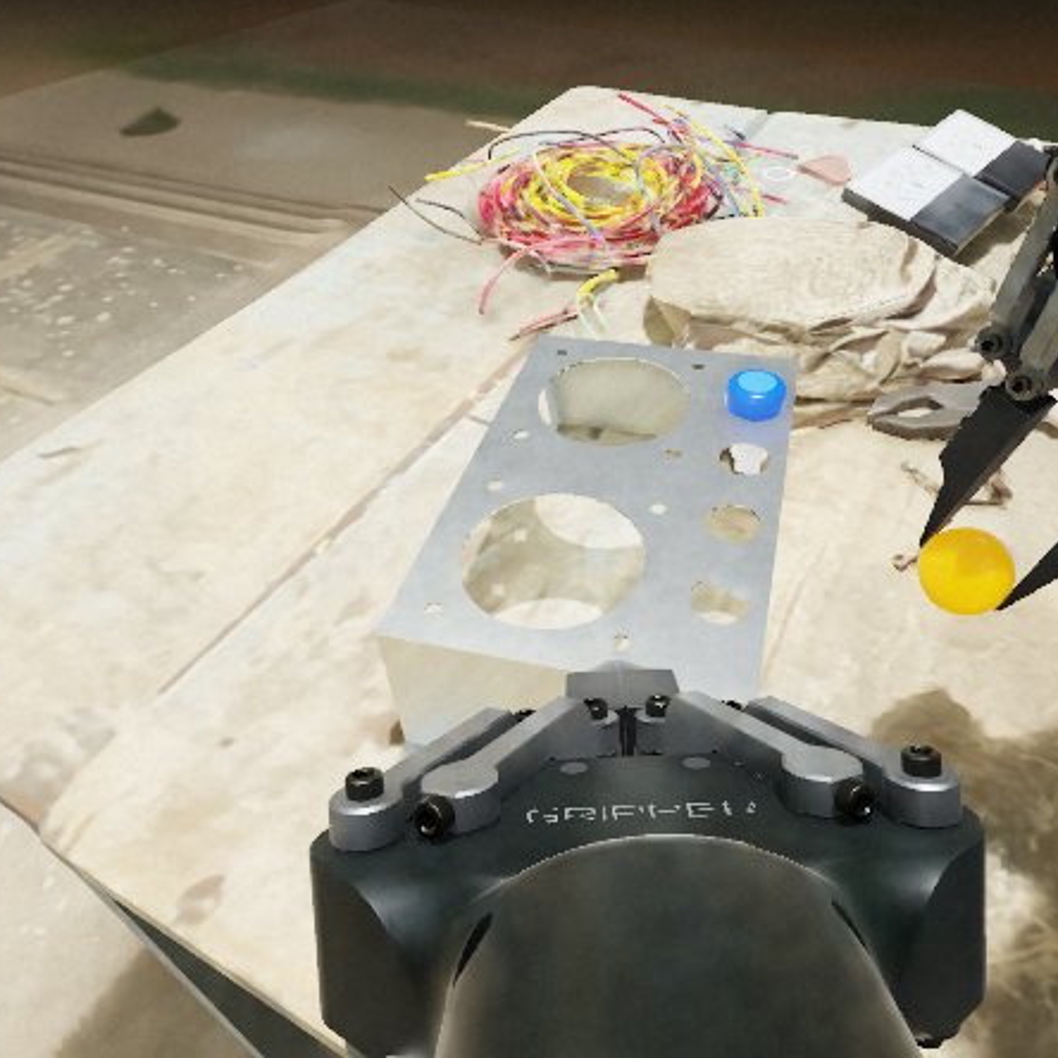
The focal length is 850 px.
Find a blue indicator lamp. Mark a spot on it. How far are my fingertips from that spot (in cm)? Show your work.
Where the fingertips would meet: at (614, 663), depth ≈ 23.4 cm
Blue indicator lamp: at (754, 403), depth ≈ 37.7 cm
Forward = object depth − fingertip depth = 37.7 − 23.4 = 14.3 cm
Right of the fingertips ≈ 6.9 cm
Down from the fingertips ≈ -8.5 cm
Distance = √(forward² + right² + down²) = √(14.3² + 6.9² + (-8.5)²) = 18.0 cm
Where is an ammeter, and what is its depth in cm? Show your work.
Pixel: (1025, 165)
Edges: (941, 124), (1036, 190)
Span in the image = √((1036 − 941)² + (190 − 124)²) = 116 px
Physical span ≈ 9.0 cm
Distance from the camera = focal length × physical span ÷ span in the image = 850 × 9.0 ÷ 116 = 65.9 cm
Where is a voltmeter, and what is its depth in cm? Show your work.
Pixel: (892, 194)
Edges: (864, 171), (981, 230)
Span in the image = √((981 − 864)² + (230 − 171)²) = 131 px
Physical span ≈ 9.0 cm
Distance from the camera = focal length × physical span ÷ span in the image = 850 × 9.0 ÷ 131 = 58.4 cm
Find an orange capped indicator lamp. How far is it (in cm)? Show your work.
Pixel: (985, 580)
Edges: (952, 614), (980, 529)
Span in the image = √((980 − 952)² + (614 − 529)²) = 89 px
Physical span ≈ 2.7 cm
Distance from the camera = focal length × physical span ÷ span in the image = 850 × 2.7 ÷ 89 = 25.8 cm
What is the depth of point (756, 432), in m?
0.376
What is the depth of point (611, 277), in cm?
61.0
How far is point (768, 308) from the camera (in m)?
0.489
